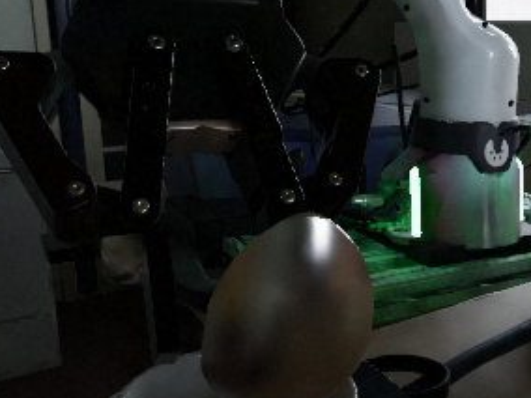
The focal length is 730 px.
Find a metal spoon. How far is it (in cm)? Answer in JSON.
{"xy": [270, 341], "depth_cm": 16.8}
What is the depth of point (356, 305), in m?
0.174
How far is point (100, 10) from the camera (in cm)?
24.5
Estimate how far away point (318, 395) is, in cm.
18.4
